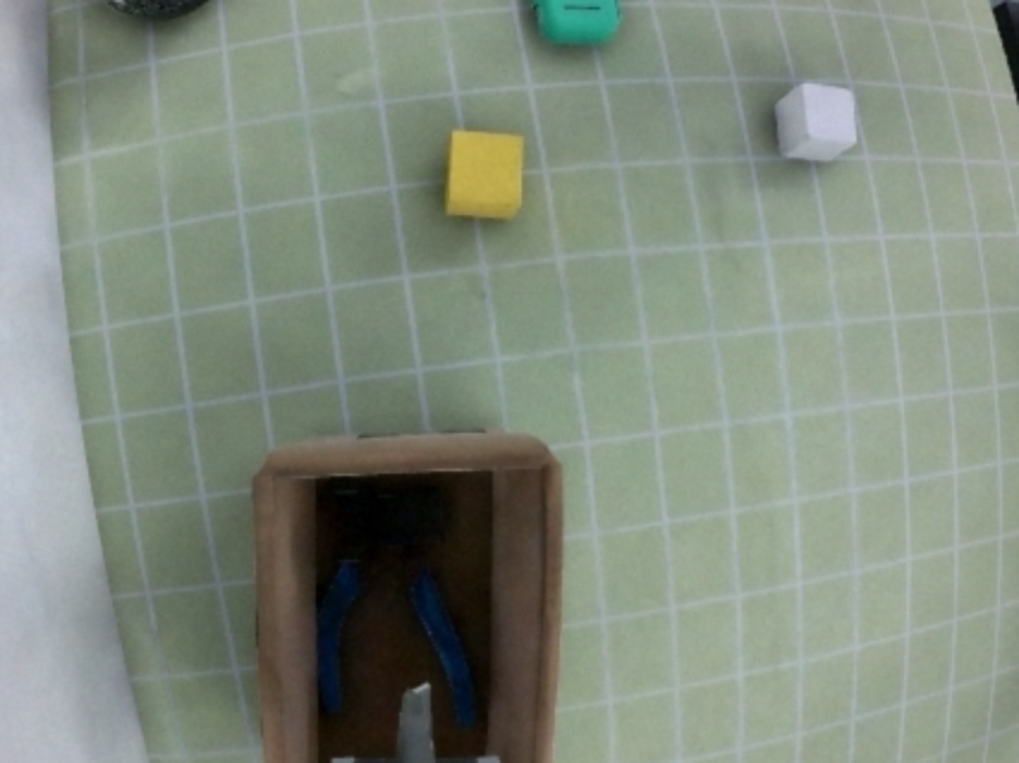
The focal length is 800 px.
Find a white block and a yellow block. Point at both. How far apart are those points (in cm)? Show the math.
White block: at (833, 130), depth ~ 35.1 cm
Yellow block: at (484, 171), depth ~ 35.2 cm
Gap across the image ~ 19.2 cm
Depth gap = 35.2 - 35.1 = 0.1 cm
Straight-line distance = sqrt(gap across the image**2 + depth gap**2) = sqrt(19.2**2 + 0.1**2) = 19.2 cm
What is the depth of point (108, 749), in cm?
36.6
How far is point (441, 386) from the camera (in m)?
0.40
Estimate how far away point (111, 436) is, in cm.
39.8
